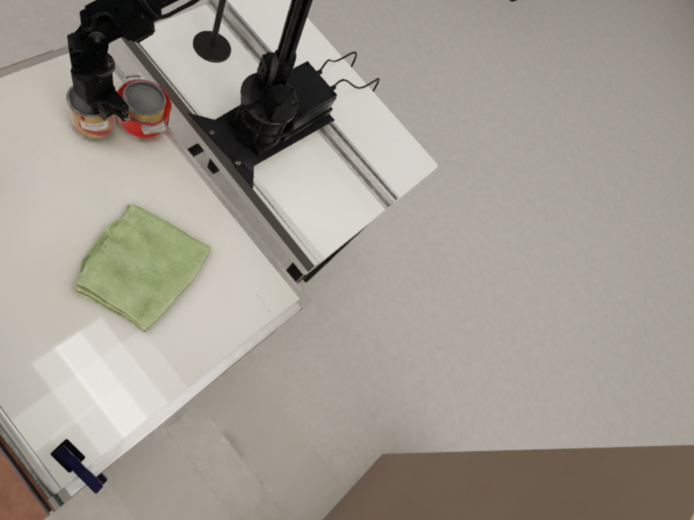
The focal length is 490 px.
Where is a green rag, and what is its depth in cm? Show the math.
Pixel: (135, 281)
Endpoints: (113, 312), (166, 220)
Size in the image = sqrt((166 - 113)**2 + (312 - 220)**2) = 106 px
Physical size ~ 16.3 cm
Depth = focal length * physical size / size in the image = 490 * 16.3 / 106 = 75.3 cm
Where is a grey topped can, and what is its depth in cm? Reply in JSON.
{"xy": [86, 129], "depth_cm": 77.1}
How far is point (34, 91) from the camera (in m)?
0.798
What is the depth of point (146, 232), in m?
0.766
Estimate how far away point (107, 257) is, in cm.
72.6
